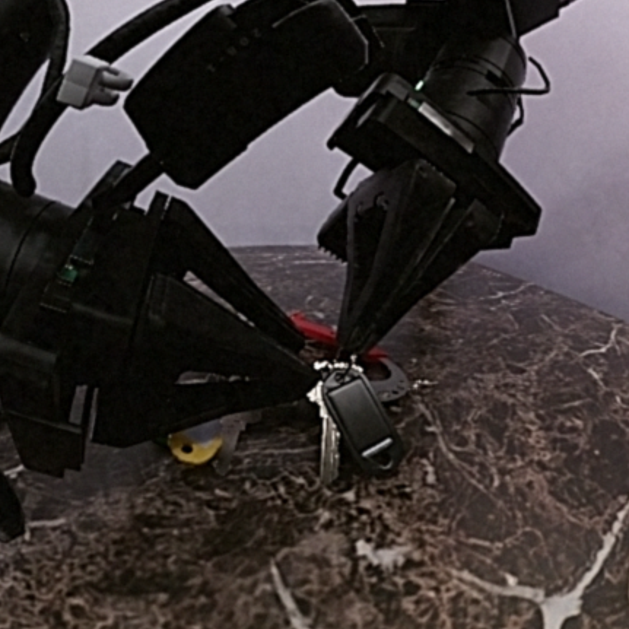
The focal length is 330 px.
How far from the spot at pixel (539, 520) is the keyring seen at (380, 387)?
A. 10.7 cm
B. 2.3 cm
C. 23.2 cm
D. 4.9 cm
Answer: A
i need the depth for the spot at pixel (400, 177)
A. 23.7 cm
B. 11.2 cm
Answer: B
Say the depth of the spot at pixel (511, 574).
A. 10.8 cm
B. 7.6 cm
Answer: B
Let me check the distance from the spot at pixel (479, 203) to the spot at pixel (289, 276).
A. 21.5 cm
B. 30.3 cm
Answer: B
From this vantage point, how far off is the spot at pixel (146, 175)?
A. 3.8 cm
B. 6.8 cm
C. 12.2 cm
Answer: B
How far does the camera sit from the keyring seen at (380, 387)?
A. 37.7 cm
B. 17.4 cm
C. 8.0 cm
Answer: B
is the camera less than 4.5 cm away from the spot at pixel (479, 203)
A. Yes
B. No
Answer: B
Length of the straight line joining the spot at pixel (511, 574) and the spot at pixel (444, 159)?
A. 9.3 cm
B. 15.5 cm
Answer: B
